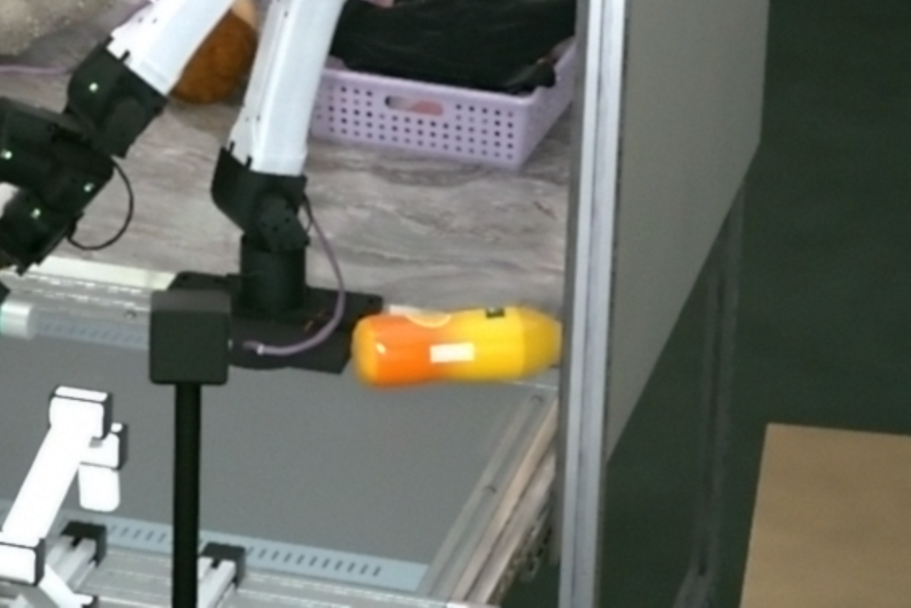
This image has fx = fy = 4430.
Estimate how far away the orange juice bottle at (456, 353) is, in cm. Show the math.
Actual span ≈ 6.0 cm
Endpoints: (454, 313), (458, 380)
Span in pixels = sqrt((458 - 454)^2 + (380 - 313)^2) = 67 px
Distance = focal length * actual span / span in pixels = 4430 * 6.0 / 67 = 396.7 cm
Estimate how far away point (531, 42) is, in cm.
456.6
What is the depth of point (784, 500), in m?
3.834
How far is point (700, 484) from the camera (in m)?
4.901
